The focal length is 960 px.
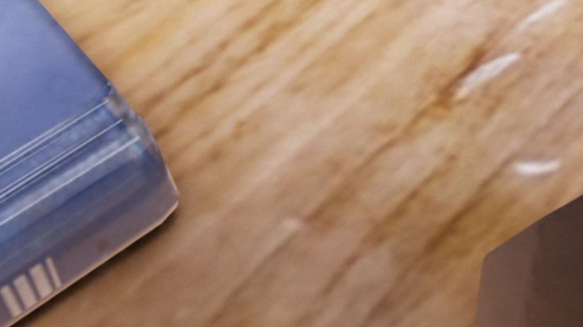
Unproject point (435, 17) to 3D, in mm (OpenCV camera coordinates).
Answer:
(25, -25, 167)

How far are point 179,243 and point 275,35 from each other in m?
0.042

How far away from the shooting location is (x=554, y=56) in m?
0.164

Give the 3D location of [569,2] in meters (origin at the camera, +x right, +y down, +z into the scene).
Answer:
(0.049, -0.028, 0.170)

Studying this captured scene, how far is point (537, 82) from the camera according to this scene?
161 millimetres

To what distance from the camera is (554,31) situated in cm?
16.7

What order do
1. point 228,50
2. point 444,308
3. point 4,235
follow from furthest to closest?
point 228,50
point 444,308
point 4,235

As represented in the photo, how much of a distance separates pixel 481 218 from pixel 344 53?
37 mm

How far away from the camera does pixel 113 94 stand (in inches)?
5.07

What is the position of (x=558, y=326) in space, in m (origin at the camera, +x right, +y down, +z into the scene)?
(0.019, 0.012, 0.069)

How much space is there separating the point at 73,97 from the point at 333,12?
57 mm

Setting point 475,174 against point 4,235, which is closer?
point 4,235

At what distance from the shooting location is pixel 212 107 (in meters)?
0.155

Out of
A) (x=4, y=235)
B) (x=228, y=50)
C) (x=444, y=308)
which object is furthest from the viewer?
(x=228, y=50)

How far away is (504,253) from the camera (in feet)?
0.270

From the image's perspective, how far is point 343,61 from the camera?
161mm

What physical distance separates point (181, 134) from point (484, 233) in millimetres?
50

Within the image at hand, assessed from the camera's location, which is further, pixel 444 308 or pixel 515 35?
pixel 515 35

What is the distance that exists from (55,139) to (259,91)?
0.139 ft

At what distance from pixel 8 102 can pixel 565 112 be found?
8.8 centimetres

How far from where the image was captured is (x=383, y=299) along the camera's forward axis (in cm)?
13.9

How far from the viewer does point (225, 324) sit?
5.34 inches
